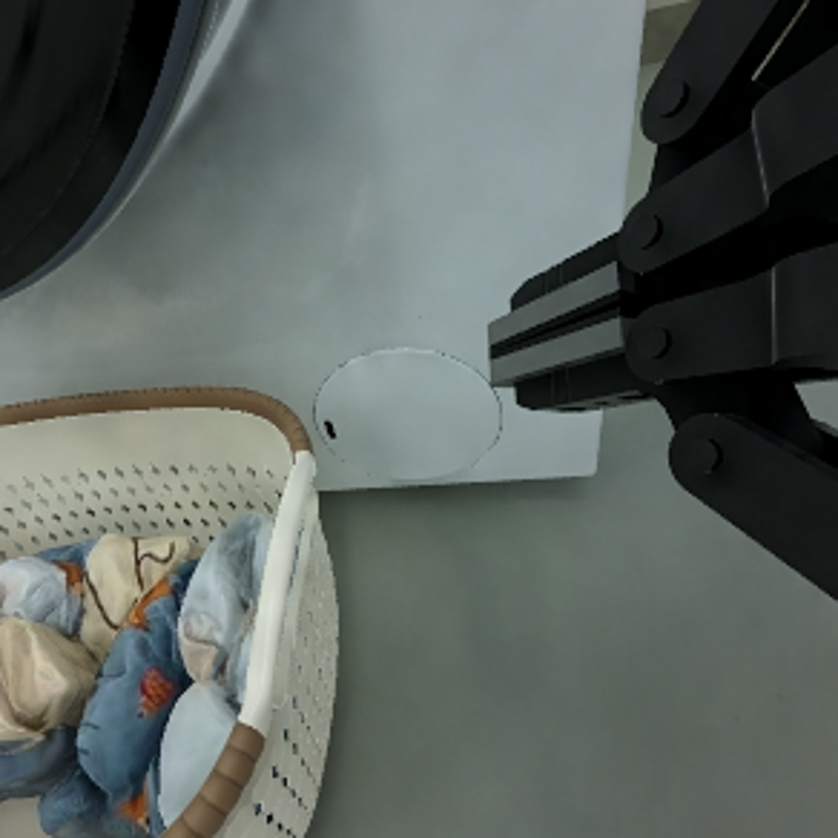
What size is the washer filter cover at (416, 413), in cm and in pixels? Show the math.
True size: about 10.6 cm
Edge pixels: (316, 413), (501, 413)
Apparent size = 501 - 316 = 185 px
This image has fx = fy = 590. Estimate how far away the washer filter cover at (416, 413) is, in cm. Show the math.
Depth = focal length * true size / apparent size = 590 * 10.6 / 185 = 33.8 cm
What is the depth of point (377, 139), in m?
0.232
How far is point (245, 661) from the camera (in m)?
0.284
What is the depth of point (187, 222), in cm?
26.7
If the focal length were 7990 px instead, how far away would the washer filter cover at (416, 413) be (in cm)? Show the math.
Depth = focal length * true size / apparent size = 7990 * 10.6 / 185 = 457.8 cm
